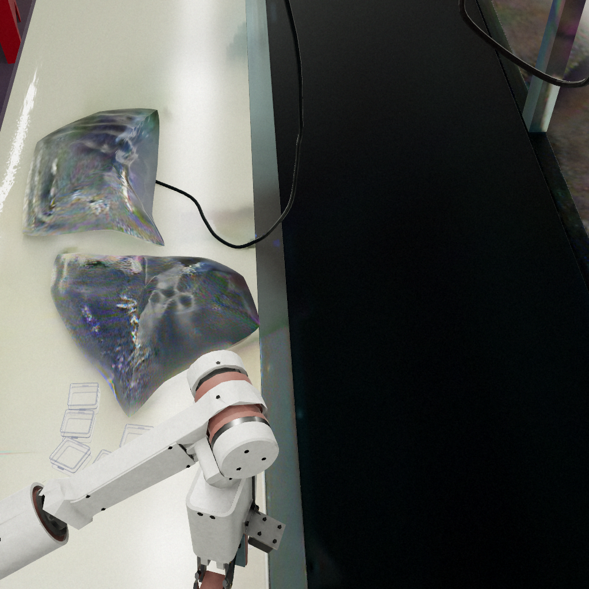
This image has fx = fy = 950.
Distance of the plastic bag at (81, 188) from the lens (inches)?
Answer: roughly 57.7 inches
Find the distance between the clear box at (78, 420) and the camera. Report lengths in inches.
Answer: roughly 46.5 inches
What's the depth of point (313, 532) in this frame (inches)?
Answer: roughly 43.7 inches
